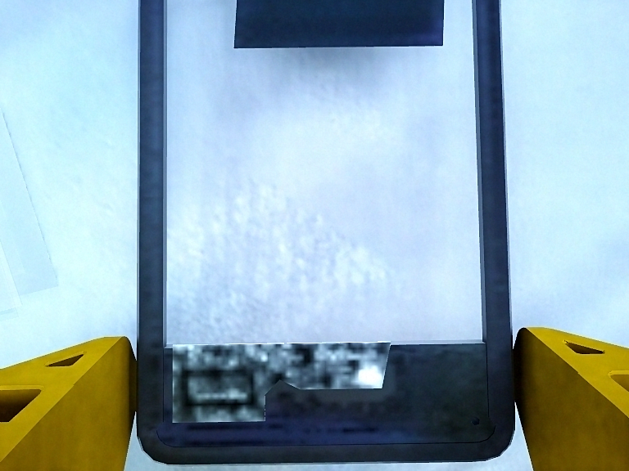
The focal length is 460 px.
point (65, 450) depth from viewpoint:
0.068 m
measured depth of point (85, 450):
0.074 m
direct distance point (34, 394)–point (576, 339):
0.092 m
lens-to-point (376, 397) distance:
0.091 m
